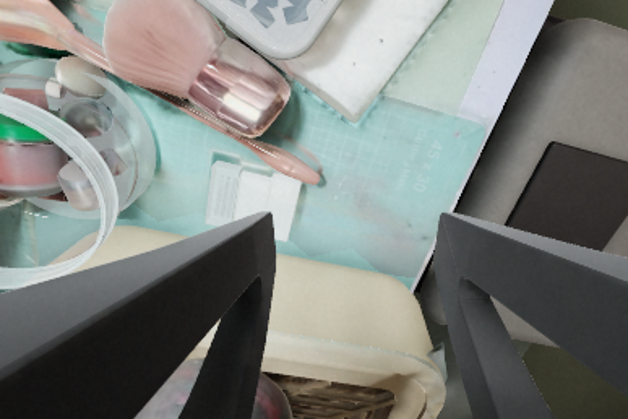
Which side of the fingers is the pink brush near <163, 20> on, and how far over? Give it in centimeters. left by 7.2 centimeters
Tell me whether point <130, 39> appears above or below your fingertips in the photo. above
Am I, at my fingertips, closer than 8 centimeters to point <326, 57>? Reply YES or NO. NO
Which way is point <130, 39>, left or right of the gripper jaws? left
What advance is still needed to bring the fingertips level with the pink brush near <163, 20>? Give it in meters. 0.080 meters
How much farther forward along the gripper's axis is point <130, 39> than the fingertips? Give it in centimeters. 7.5 centimeters
